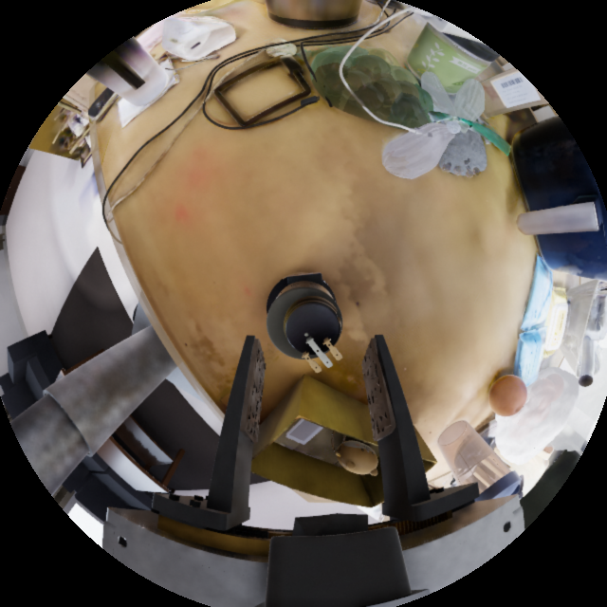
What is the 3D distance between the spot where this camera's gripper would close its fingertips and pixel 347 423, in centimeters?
14.1

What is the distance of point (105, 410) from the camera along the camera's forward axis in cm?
25.4

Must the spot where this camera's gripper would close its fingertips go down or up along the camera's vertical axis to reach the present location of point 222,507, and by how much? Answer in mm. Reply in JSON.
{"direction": "down", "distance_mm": 40}

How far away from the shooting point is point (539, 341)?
0.20 meters

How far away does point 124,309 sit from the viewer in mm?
1008

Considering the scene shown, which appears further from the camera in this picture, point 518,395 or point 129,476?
point 129,476

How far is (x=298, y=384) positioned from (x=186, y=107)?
378 millimetres

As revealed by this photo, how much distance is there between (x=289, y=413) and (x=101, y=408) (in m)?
0.37

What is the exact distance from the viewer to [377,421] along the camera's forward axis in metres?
0.08

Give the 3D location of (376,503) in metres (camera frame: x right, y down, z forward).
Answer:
(0.112, 0.309, 0.224)

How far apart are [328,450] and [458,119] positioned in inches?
19.00

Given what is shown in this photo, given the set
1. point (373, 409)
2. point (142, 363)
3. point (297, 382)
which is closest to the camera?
point (373, 409)

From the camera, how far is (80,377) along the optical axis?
240 millimetres

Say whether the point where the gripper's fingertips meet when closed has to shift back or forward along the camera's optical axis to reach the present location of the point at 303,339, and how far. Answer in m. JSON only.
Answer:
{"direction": "forward", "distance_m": 0.033}

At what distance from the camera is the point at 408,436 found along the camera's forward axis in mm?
63

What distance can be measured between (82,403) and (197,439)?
133.3 cm

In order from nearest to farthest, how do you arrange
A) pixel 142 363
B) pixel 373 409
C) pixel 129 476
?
pixel 373 409, pixel 142 363, pixel 129 476

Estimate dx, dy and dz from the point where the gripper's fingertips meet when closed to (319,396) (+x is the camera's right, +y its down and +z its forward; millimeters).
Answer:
(11, 75, 110)

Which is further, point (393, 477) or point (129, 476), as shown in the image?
point (129, 476)

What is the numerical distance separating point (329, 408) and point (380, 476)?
195mm

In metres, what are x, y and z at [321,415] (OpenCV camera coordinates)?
(0.017, 0.108, 0.191)

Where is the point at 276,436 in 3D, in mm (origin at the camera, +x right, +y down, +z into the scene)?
(-26, 130, 185)

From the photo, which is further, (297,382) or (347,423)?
(297,382)

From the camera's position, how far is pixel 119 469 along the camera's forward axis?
33.34 inches

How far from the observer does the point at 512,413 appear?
20.0 centimetres

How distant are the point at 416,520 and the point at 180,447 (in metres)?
1.89

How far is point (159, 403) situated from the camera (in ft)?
3.79
